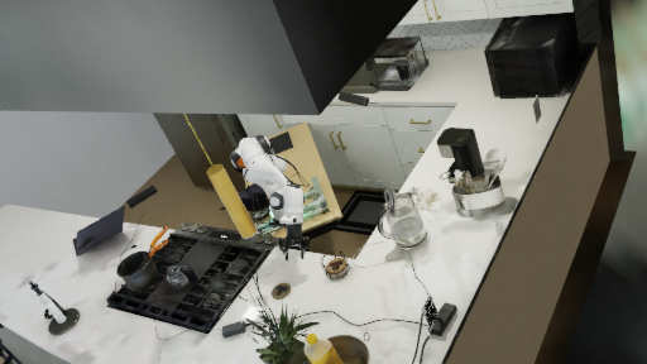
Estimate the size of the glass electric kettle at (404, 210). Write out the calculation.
Real size ≈ 24.8 cm
Edge pixels: (397, 243), (409, 193)
Size in pixels = √((409 - 397)² + (243 - 193)²) = 51 px
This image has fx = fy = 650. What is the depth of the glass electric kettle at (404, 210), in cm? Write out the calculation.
Depth = focal length × real size / size in pixels = 650 × 24.8 / 51 = 316.1 cm
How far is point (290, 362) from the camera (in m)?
2.538
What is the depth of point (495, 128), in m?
3.543
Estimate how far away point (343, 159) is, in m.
4.821
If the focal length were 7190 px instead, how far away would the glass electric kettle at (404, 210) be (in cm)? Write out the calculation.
Depth = focal length × real size / size in pixels = 7190 × 24.8 / 51 = 3496.3 cm
